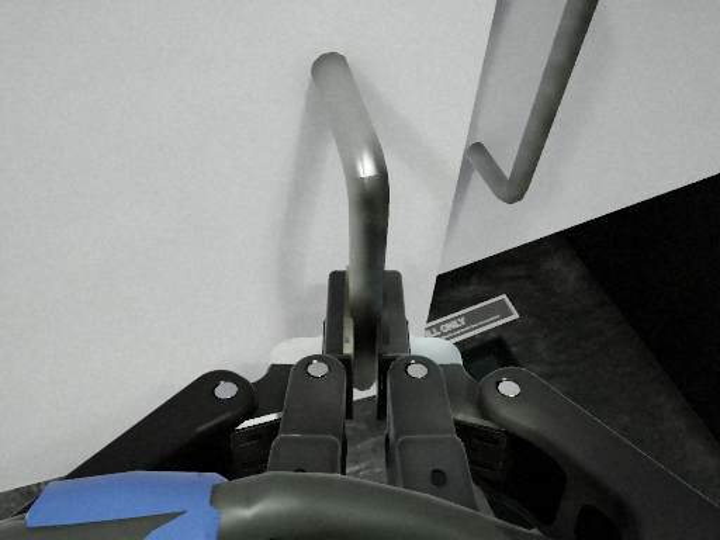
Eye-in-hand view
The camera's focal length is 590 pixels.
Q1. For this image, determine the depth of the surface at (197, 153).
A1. 130 mm

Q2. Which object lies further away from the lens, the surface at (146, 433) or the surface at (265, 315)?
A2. the surface at (265, 315)

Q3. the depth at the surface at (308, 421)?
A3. 115 mm

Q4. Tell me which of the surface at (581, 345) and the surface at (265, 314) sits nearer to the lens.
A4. the surface at (265, 314)

